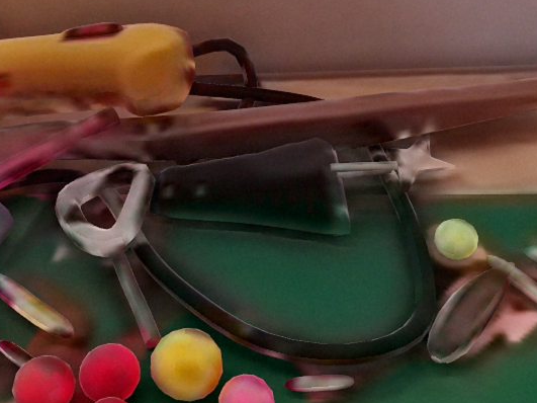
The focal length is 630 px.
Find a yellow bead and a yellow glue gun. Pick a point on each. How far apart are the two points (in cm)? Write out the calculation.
Yellow bead: at (178, 360), depth ≈ 10.4 cm
Yellow glue gun: at (51, 74), depth ≈ 16.5 cm
Gap in the image plane ≈ 6.8 cm
Depth gap = 16.5 − 10.4 = 6.1 cm
Total distance = √(gap in the image plane² + depth gap²) = √(6.8² + 6.1²) = 9.1 cm
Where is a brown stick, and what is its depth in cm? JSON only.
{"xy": [150, 137], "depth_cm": 16.2}
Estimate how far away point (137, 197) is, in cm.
14.3
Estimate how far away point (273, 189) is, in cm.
14.8
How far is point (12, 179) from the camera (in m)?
0.15
